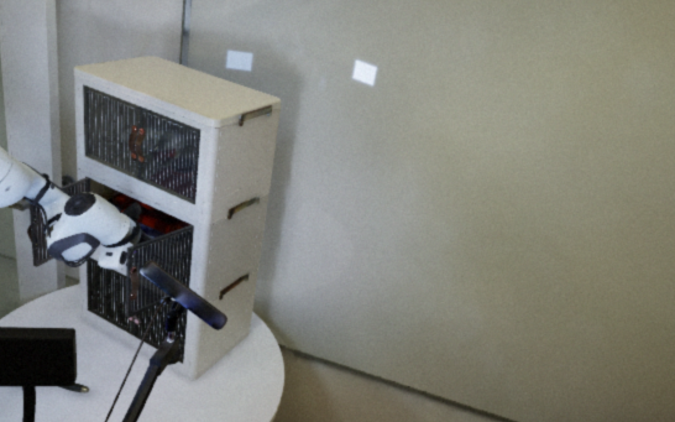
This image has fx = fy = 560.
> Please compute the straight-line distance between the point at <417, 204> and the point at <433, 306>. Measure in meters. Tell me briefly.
Roughly 0.37 metres.
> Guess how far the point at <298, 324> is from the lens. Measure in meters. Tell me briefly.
2.07 metres.
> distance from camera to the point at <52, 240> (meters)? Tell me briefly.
1.31 metres from the camera.
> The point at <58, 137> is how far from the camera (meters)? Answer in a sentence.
The point at <58, 137> sits about 1.86 metres away.
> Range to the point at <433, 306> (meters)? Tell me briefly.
Maybe 1.89 metres.
